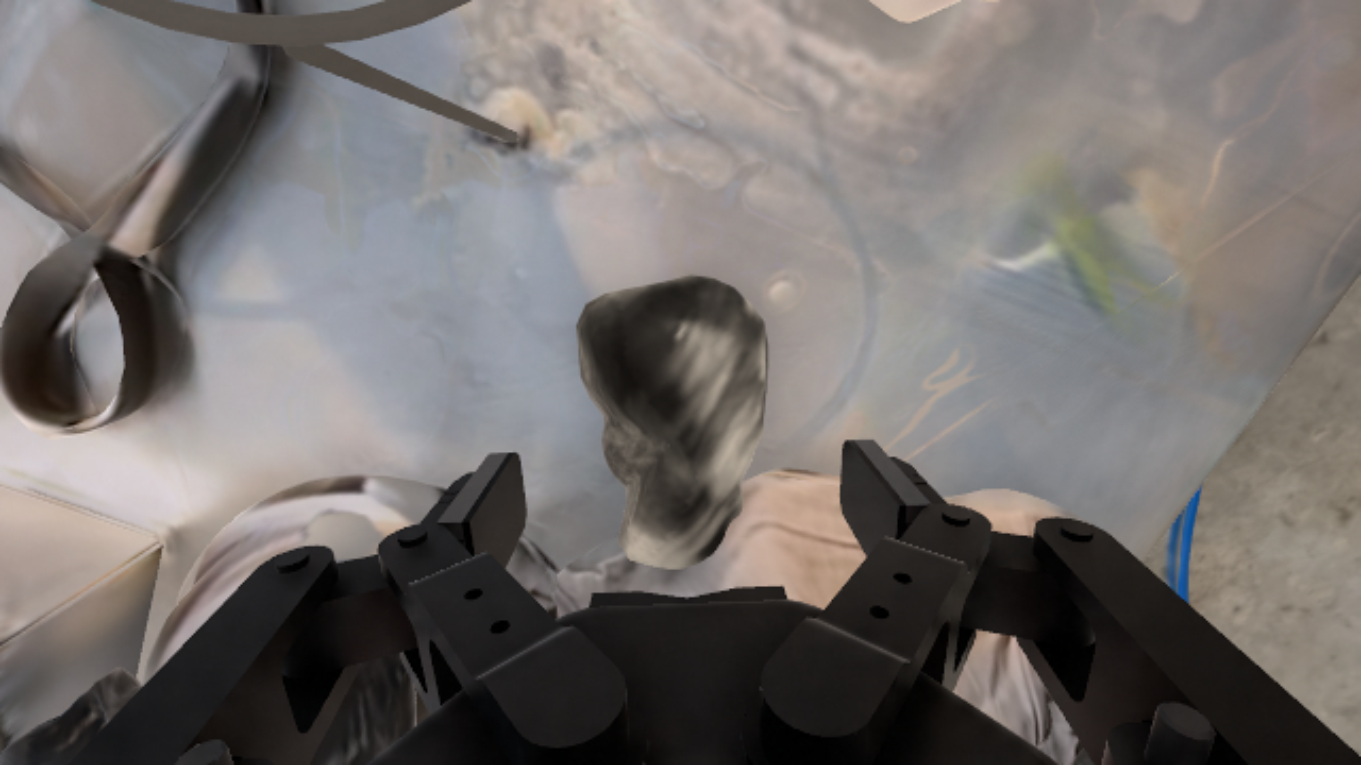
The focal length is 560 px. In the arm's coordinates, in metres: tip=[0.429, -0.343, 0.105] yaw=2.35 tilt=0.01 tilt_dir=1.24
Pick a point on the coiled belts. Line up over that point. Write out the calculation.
Coiled belts: at (37, 377)
Going straight down, the gripper lands at: (677, 386)
Gap right in the image ≈ -0.265 m
Gap up in the image ≈ 0.012 m
Image right, in the arm's axes = (cos(yaw), sin(yaw)) = (cos(2.35), sin(2.35)) = (-0.703, 0.711)
Image up, in the arm's axes = (-sin(yaw), cos(yaw)) = (-0.711, -0.703)
Move = gap right * image right + gap up * image up = -0.265 * (-0.703, 0.711) + 0.012 * (-0.711, -0.703) = (0.178, -0.197) m
New position = tip + move = (0.429, -0.343) + (0.178, -0.197) = (0.607, -0.540) m
Length of the move = sqrt(0.178^2 + (-0.197)^2) = 0.266 m
Lined up before moving (within 0.02 m)? 0.266 >= 0.02, so no
